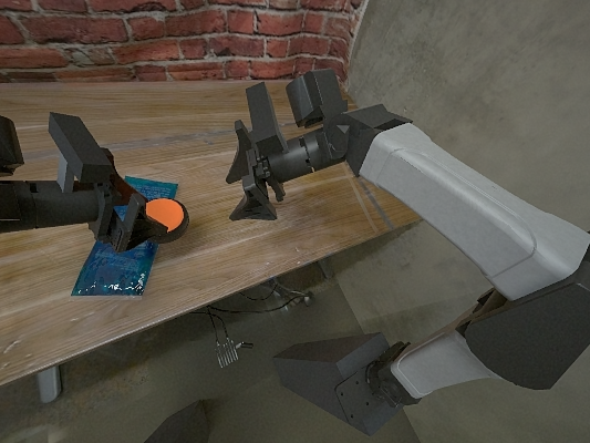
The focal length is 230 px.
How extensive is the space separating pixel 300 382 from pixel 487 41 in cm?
115.9

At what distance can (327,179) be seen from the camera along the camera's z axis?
29.57 inches

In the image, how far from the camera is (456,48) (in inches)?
25.11

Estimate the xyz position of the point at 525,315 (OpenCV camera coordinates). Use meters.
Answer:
(0.174, 0.071, 0.172)

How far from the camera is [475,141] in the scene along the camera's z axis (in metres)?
0.654

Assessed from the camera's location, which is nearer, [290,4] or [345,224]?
[345,224]

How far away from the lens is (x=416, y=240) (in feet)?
2.991

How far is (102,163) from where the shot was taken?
0.841 feet

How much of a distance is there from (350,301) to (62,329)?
131.6 centimetres

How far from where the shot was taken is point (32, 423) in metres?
0.943

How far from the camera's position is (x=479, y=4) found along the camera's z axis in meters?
0.573

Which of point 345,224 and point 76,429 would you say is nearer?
point 345,224

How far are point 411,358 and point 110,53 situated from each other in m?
1.001

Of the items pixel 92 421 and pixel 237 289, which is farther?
pixel 92 421

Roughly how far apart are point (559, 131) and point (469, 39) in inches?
12.76

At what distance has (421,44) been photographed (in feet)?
2.349

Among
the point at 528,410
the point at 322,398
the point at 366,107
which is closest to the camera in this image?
the point at 366,107

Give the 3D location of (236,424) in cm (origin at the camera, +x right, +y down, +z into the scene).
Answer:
(-26.6, 93.1, 107.9)

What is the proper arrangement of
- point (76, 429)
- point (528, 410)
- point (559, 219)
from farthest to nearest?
point (76, 429)
point (528, 410)
point (559, 219)

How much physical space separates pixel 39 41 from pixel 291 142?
0.725 metres

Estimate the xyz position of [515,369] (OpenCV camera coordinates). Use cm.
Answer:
(18.9, 12.7, 19.5)

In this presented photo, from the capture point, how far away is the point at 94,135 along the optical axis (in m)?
0.624

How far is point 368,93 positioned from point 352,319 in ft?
4.038
